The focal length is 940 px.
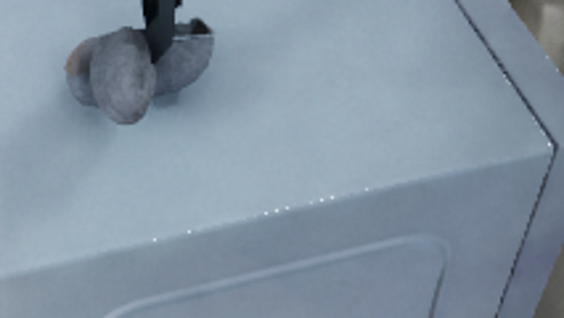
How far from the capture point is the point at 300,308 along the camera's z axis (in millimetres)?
490

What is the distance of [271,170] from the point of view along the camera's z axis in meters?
0.44

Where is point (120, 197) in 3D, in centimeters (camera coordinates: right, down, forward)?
(-7.4, 1.8, 43.1)

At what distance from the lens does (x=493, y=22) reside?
520mm

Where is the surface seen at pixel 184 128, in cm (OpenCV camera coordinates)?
(-4.8, -1.5, 46.0)

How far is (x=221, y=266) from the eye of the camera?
0.45 m

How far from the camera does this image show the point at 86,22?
511 millimetres

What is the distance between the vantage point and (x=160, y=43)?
1.400 ft

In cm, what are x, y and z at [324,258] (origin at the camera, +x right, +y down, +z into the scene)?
(2.1, 4.9, 46.6)

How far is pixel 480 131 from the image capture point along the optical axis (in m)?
0.46

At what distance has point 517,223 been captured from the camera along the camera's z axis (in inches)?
19.67

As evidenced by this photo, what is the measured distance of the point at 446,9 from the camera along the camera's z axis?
20.70 inches
